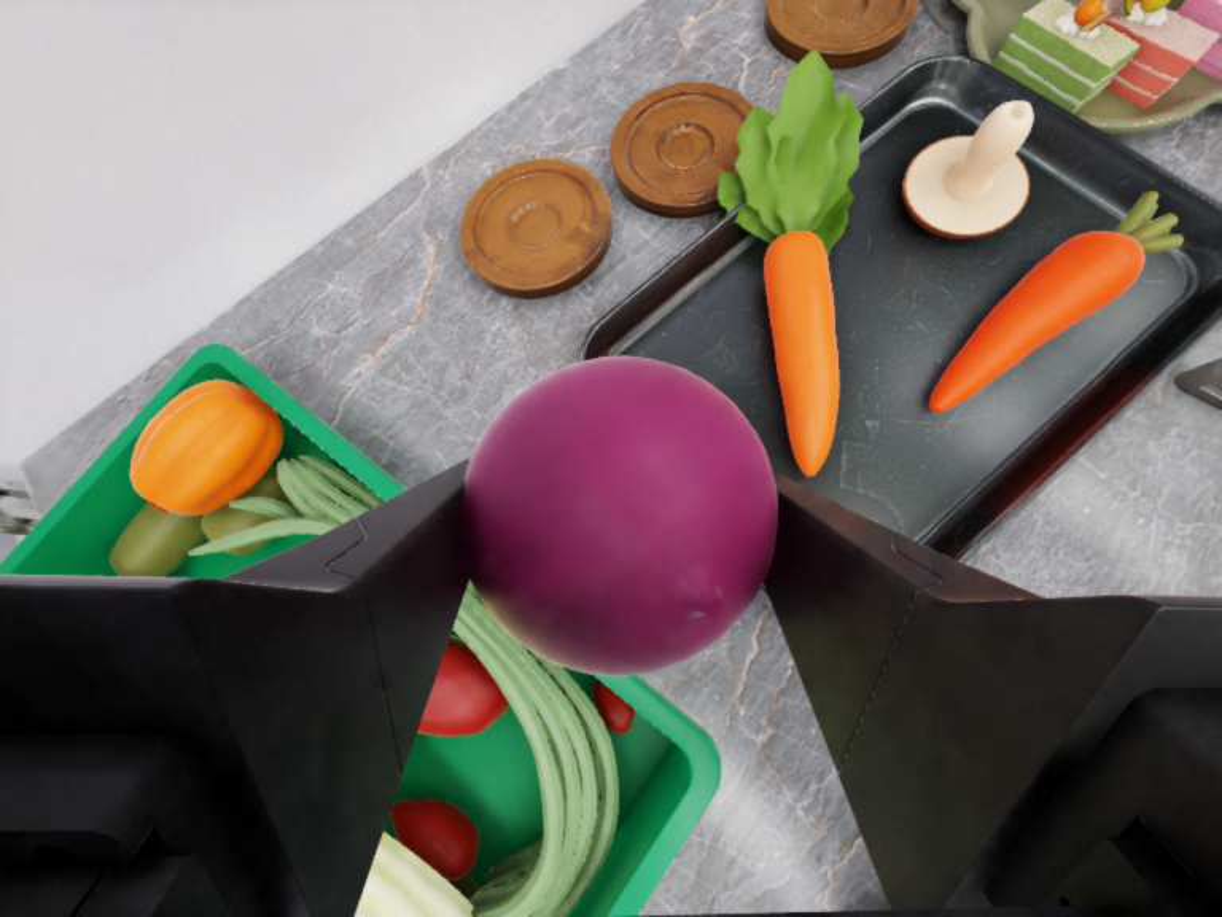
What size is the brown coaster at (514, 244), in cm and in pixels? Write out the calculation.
Real size ≈ 11.0 cm
Edges: (467, 263), (607, 193)
Apparent size = √((607 − 467)² + (263 − 193)²) = 157 px
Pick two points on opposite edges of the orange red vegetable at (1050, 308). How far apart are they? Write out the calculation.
Real size ≈ 3.8 cm
Edges: (1027, 274), (1064, 329)
Apparent size = √((1064 − 1027)² + (329 − 274)²) = 66 px
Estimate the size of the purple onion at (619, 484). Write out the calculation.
Real size ≈ 5.5 cm
Edges: (619, 356), (619, 676)
Apparent size = 676 − 356 = 320 px
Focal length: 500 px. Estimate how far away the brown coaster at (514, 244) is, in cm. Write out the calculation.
Depth = focal length × real size / apparent size = 500 × 11.0 / 157 = 35.0 cm
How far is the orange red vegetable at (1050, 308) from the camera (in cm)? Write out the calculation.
Depth = focal length × real size / apparent size = 500 × 3.8 / 66 = 28.8 cm
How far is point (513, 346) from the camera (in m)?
0.348
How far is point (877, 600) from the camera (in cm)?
7.0
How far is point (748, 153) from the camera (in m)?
0.307
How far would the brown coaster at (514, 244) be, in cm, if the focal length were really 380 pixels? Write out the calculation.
Depth = focal length × real size / apparent size = 380 × 11.0 / 157 = 26.6 cm
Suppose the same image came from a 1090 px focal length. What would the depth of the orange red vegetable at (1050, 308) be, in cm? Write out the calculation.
Depth = focal length × real size / apparent size = 1090 × 3.8 / 66 = 62.8 cm
